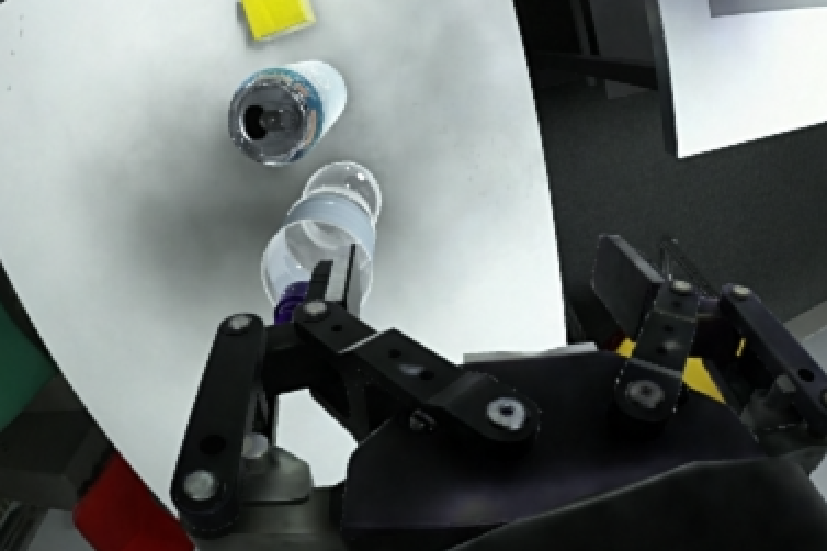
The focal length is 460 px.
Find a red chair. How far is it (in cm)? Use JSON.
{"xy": [112, 516], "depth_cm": 82.6}
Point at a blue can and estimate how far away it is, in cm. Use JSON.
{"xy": [270, 106], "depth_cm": 27.4}
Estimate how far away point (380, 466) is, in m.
0.066
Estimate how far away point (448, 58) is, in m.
0.421
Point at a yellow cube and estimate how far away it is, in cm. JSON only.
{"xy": [279, 7], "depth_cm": 35.5}
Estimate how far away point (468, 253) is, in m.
0.492
